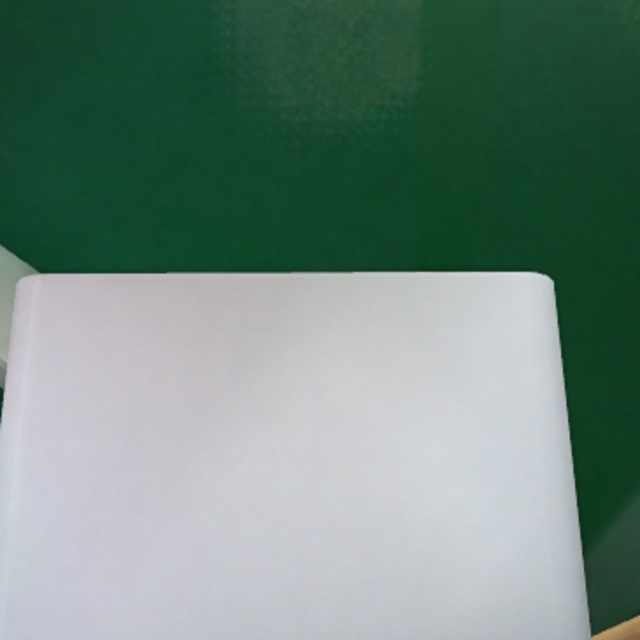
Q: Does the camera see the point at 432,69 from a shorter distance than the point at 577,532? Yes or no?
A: no
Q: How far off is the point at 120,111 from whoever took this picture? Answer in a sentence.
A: It's 21.4in away.
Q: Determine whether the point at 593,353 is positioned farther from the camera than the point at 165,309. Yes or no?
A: yes
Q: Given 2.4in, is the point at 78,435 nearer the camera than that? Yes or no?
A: no
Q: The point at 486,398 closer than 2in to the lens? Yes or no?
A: no
